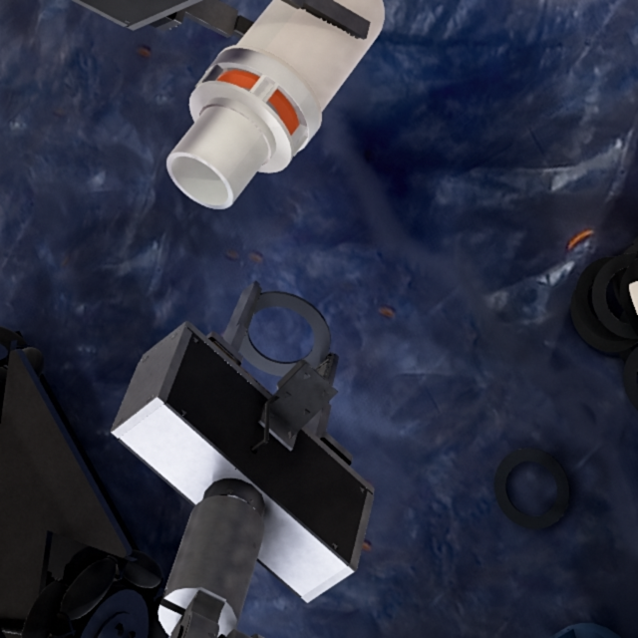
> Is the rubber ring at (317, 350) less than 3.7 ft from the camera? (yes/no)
No.
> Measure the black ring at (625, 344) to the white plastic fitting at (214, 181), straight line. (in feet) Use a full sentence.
The vector from the black ring at (625, 344) to the white plastic fitting at (214, 181) has a length of 1.3 ft.
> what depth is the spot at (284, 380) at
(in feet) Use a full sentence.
The image puts the spot at (284, 380) at a depth of 4.3 ft.
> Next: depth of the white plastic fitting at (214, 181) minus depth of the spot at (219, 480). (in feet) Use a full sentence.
The distance from the camera to the white plastic fitting at (214, 181) exceeds that to the spot at (219, 480) by 0.6 ft.
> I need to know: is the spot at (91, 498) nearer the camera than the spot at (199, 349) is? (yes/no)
No.
